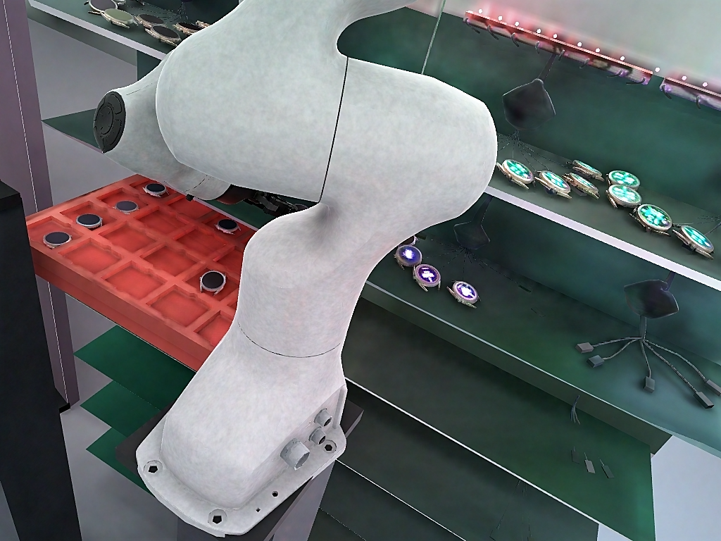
[request] State how much farther from the camera the red tray at pixel (195, 363) is than the watch at pixel (626, 196).
(a) 419 mm (b) 115 mm (c) 177 mm (d) 272 mm
[reply] c
[request] From the camera's viewpoint, is pixel (331, 142) closer in than pixel (222, 220)?
(a) No (b) Yes
[reply] b
[request] Which is the far one, pixel (3, 406) or pixel (386, 210)?
(a) pixel (386, 210) (b) pixel (3, 406)
[reply] b
[request] Which is the more faraway one, pixel (265, 493) or pixel (19, 210)?
(a) pixel (265, 493) (b) pixel (19, 210)
[reply] b
[request] Checking: how far is pixel (259, 35) from my camera right now?
(a) 229 mm (b) 327 mm (c) 466 mm (d) 664 mm
[reply] b
